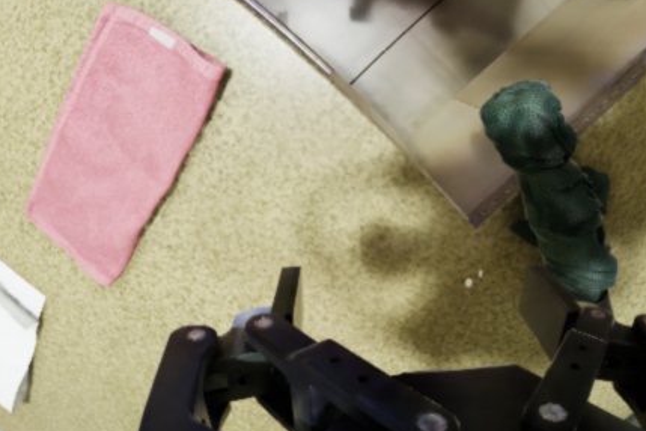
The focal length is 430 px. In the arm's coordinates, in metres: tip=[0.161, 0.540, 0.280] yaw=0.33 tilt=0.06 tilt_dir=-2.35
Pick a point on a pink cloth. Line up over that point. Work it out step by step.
Pink cloth: at (169, 83)
Spot straight below the gripper: (386, 160)
Gap right in the picture ≈ -0.188 m
Gap up in the picture ≈ 0.076 m
Picture right, in the arm's axes = (cos(yaw), sin(yaw)) = (cos(0.33), sin(0.33)) = (0.946, 0.324)
Picture up, in the arm's axes = (-sin(yaw), cos(yaw)) = (-0.324, 0.946)
Move = gap right × picture right + gap up × picture up = -0.188 × (0.946, 0.324) + 0.076 × (-0.324, 0.946) = (-0.202, 0.011) m
Goal = tip + move = (0.161, 0.540) + (-0.202, 0.011) = (-0.041, 0.551) m
Length of the move = √((-0.202)² + 0.011²) = 0.202 m
Lined up before moving (within 0.02 m)? 0.202 ≥ 0.02, so no
